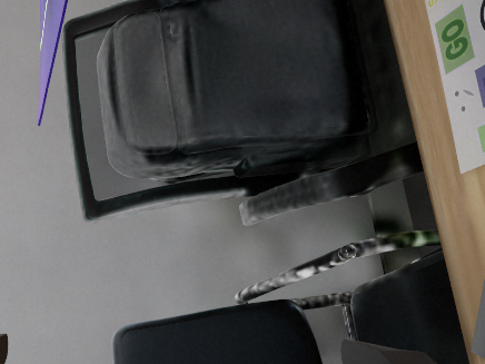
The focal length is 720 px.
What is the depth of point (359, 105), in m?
1.214
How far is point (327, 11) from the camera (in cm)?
125.5
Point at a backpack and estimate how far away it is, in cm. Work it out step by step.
Location: (255, 56)
Endpoints: (100, 98), (360, 66)
Size in the image = sqrt((360 - 100)**2 + (98 - 66)**2) = 262 px
True size ~ 45.2 cm
Distance from the camera = focal length * true size / size in the image = 720 * 45.2 / 262 = 124.2 cm
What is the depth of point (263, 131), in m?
1.206
